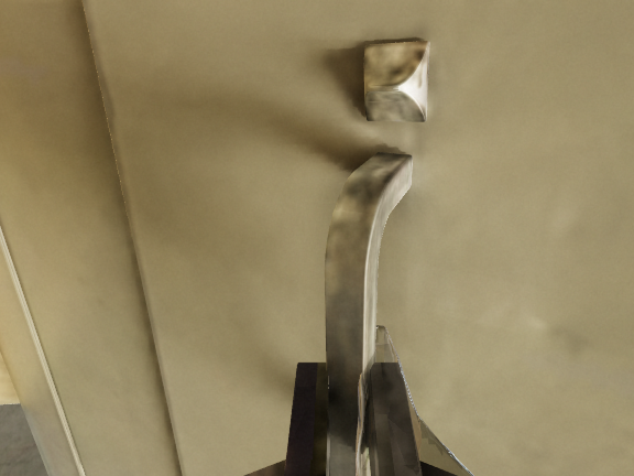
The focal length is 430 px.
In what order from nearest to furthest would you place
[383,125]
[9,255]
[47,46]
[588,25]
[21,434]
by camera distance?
[588,25], [383,125], [47,46], [9,255], [21,434]

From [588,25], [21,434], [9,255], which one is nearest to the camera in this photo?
[588,25]

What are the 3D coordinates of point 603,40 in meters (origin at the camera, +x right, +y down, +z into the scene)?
(0.051, -0.035, 0.075)

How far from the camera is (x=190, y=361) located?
16.5cm

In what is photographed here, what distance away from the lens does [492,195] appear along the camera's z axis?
0.09 metres

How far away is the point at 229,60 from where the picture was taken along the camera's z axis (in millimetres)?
109

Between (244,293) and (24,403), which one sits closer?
(244,293)

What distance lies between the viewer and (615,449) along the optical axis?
10.2 centimetres

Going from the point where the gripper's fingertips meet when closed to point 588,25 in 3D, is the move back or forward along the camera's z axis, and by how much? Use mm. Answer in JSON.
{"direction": "back", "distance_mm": 32}

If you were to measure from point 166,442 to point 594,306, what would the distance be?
18.9 centimetres

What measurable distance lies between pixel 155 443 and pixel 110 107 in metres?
0.16

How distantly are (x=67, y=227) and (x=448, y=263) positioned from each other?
14.8 cm

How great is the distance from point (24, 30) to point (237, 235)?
0.320ft

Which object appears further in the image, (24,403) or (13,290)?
(24,403)

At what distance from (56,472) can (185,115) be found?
269 millimetres

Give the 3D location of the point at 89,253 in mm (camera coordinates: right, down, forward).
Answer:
(-89, 6, 174)

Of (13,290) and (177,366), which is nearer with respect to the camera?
(177,366)

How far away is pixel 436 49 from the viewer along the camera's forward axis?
3.43 inches

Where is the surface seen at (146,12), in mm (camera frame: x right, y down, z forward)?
(-44, -59, 115)

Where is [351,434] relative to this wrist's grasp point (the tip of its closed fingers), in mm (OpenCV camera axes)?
(1, 10, -11)

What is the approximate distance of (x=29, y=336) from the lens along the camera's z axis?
0.22 meters

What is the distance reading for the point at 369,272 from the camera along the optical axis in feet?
0.26

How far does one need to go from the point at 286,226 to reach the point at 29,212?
0.13m

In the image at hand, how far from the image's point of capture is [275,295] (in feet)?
0.44

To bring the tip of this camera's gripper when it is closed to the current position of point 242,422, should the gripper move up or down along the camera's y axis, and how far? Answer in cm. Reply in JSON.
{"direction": "down", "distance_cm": 3.7}

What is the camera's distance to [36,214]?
0.18 m

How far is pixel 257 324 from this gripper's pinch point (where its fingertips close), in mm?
44
